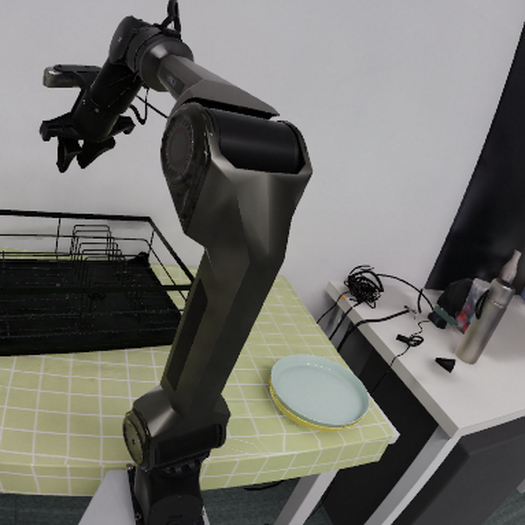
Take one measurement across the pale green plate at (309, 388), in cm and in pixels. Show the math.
Physical size ≈ 18.3 cm
Edges: (271, 375), (368, 407)
Apparent size = √((368 - 271)² + (407 - 375)²) = 102 px
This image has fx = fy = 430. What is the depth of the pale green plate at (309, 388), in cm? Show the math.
Distance from the camera = focal length · physical size / apparent size = 430 · 18.3 / 102 = 77.1 cm
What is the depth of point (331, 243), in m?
1.193
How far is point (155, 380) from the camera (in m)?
0.655
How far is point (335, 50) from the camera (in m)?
0.939
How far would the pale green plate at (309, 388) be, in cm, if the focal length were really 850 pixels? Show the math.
Distance from the camera = focal length · physical size / apparent size = 850 · 18.3 / 102 = 152.5 cm
